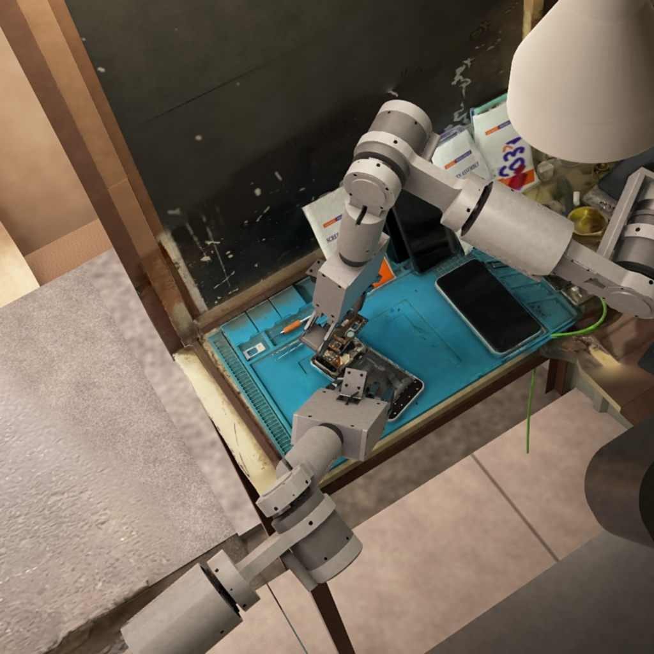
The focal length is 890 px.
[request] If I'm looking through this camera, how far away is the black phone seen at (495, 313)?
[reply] Maybe 4.1 ft.
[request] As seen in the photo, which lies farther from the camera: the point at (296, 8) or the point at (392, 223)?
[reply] That's the point at (392, 223).
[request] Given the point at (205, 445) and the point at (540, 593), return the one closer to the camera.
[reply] The point at (540, 593) is nearer the lens.
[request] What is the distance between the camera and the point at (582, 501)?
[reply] That's 6.6 ft.
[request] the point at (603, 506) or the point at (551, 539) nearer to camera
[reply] The point at (603, 506) sits closer.
